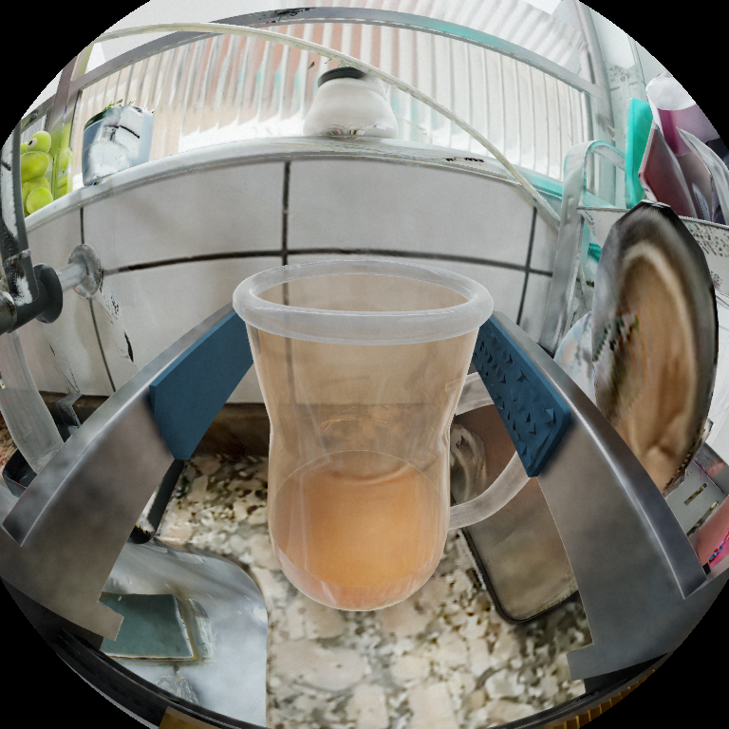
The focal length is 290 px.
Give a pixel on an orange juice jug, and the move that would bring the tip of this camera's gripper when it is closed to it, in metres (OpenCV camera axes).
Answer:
(370, 391), offset (0.001, 0.017, -0.029)

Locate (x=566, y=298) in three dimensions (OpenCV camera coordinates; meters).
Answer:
(0.156, -0.051, 0.185)

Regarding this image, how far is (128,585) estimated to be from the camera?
0.603ft

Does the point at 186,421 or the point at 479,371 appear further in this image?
the point at 479,371

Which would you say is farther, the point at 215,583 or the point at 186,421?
the point at 215,583

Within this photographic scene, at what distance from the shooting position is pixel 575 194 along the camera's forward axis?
15.2cm

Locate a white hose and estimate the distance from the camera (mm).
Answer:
(341, 57), 93 mm

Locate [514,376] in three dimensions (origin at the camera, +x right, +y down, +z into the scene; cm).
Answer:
(3.6, 0.3, 6.4)

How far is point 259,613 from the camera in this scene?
20.0 centimetres

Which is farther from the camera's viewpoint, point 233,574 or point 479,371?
point 233,574

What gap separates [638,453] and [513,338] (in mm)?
58

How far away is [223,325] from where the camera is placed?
71mm

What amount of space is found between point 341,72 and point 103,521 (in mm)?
258

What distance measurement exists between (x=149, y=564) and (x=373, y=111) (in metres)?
0.433

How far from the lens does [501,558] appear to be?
0.455ft

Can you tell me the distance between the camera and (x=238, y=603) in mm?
203

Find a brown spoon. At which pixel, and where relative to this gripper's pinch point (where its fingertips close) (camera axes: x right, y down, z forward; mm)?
(673,339), offset (68, 6, -56)

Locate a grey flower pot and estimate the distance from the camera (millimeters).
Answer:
(134, 129), 133 millimeters

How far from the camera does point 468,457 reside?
19.5 cm

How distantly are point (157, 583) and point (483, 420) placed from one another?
36.3cm

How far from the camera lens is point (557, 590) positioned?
0.093 meters
